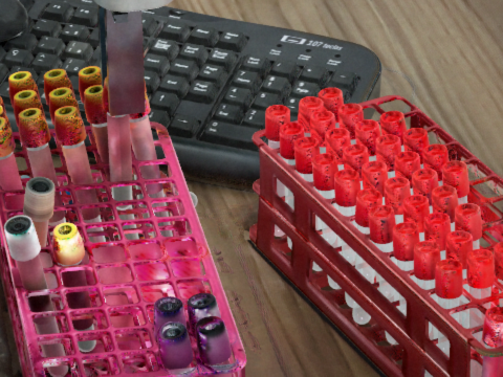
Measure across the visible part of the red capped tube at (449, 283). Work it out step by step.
Real size ≈ 1.4 cm
Edge pixels: (435, 283), (462, 283)
Size in the image = 462 − 435 = 27 px
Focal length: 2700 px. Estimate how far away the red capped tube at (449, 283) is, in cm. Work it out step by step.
Distance from the camera = focal length × real size / size in the image = 2700 × 1.4 / 27 = 140.0 cm
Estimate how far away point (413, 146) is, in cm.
151.5
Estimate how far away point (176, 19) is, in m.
1.749
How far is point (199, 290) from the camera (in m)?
1.473
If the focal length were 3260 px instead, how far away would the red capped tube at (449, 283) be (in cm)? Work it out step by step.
Distance from the camera = focal length × real size / size in the image = 3260 × 1.4 / 27 = 169.0 cm
